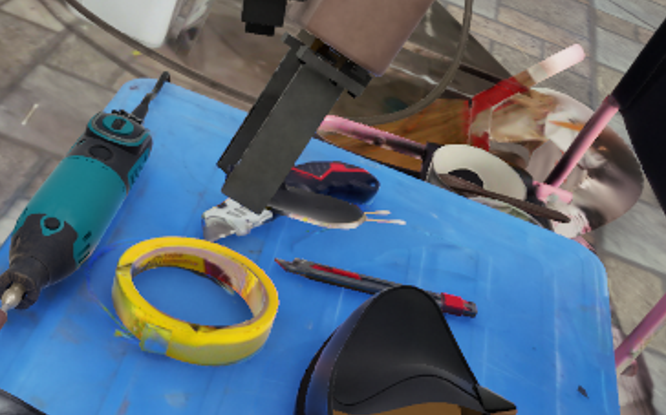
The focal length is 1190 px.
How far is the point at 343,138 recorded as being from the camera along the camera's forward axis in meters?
2.073

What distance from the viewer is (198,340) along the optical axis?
2.248 ft

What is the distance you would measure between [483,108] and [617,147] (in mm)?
292

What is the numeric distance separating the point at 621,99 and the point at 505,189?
0.573 feet

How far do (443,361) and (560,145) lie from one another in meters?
1.516

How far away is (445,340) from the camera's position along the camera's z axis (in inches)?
27.64

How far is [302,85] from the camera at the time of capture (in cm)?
64.4

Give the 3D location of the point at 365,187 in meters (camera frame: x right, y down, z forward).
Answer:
(0.024, -0.015, 0.895)

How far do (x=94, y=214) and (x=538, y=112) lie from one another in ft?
5.275

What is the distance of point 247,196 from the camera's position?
657mm

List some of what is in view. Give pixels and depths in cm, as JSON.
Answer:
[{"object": "yellow tape roll", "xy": [233, 346], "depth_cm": 69.6}]

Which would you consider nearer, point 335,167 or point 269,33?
point 269,33

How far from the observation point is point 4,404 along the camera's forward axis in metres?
0.548

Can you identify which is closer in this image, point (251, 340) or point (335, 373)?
point (335, 373)

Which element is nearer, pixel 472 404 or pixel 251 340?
pixel 472 404

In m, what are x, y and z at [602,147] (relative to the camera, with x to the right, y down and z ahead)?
(0.491, -0.110, 2.196)

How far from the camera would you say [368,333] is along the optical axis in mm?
693

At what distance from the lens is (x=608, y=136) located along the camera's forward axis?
224.4cm
